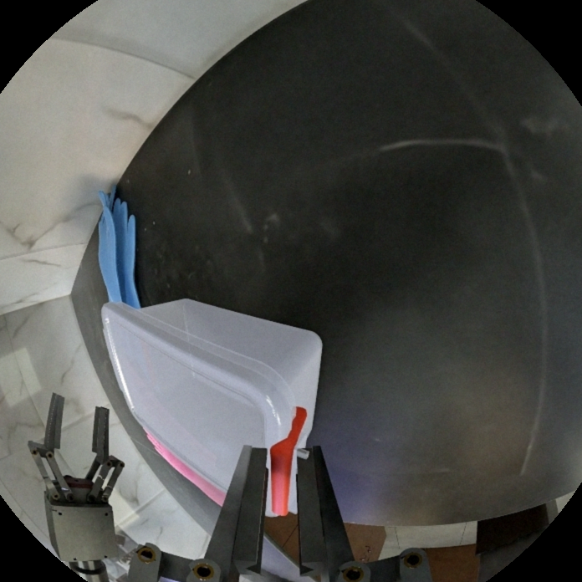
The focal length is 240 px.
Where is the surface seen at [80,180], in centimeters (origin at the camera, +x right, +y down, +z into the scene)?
(-31.2, -16.7, 23.4)

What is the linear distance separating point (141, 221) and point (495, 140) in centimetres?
37.8

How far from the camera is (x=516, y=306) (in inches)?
4.29

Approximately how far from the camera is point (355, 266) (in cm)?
15.9

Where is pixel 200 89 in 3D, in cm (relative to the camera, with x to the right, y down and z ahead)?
(-9.8, -22.1, 18.6)

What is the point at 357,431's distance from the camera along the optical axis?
0.185m

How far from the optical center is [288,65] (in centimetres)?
14.0

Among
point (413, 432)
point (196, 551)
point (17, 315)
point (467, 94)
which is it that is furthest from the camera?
point (196, 551)

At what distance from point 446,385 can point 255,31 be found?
0.364m

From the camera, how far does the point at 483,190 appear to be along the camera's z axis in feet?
0.349

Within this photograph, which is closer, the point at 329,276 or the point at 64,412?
the point at 329,276

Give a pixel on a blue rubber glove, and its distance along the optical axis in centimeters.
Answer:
(110,276), 31.1 centimeters

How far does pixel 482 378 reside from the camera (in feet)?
0.418

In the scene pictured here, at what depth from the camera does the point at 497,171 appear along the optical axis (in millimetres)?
98

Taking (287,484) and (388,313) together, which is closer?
(287,484)

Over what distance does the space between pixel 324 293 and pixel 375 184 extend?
0.279 ft

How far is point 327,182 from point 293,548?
3.219 feet

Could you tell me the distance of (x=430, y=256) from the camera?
5.27 inches
